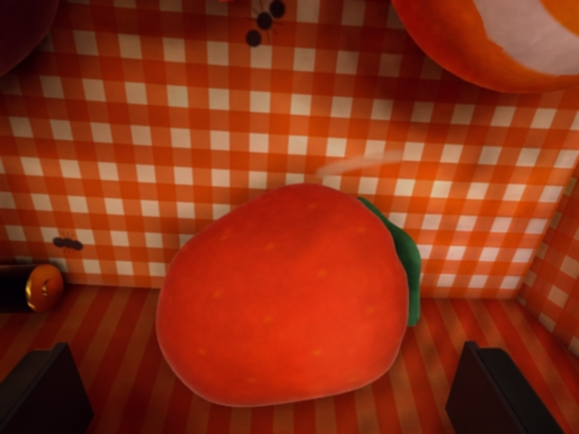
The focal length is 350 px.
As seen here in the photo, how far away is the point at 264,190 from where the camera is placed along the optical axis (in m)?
0.102

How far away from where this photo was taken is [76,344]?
0.100 m

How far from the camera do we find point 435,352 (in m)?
0.104

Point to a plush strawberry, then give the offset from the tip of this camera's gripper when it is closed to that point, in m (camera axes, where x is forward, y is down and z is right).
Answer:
(263, 297), offset (-0.019, -0.015, -0.001)

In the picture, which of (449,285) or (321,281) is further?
(449,285)

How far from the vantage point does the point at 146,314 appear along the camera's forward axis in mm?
110

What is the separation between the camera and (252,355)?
6.5 cm

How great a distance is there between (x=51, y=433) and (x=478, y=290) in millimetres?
121

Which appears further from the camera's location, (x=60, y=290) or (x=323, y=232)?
(x=60, y=290)

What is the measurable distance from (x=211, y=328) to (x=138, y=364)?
0.046 m

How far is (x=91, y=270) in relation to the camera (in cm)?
11.5

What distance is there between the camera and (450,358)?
0.103m

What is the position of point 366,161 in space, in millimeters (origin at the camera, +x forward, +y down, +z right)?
(98, -15, 21)

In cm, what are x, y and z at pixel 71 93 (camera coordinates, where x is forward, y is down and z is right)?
(9.0, -3.1, -5.5)

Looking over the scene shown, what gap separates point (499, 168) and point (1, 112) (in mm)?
134

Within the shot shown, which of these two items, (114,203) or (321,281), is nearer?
(321,281)

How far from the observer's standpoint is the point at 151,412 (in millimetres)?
88

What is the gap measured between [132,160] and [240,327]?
60mm
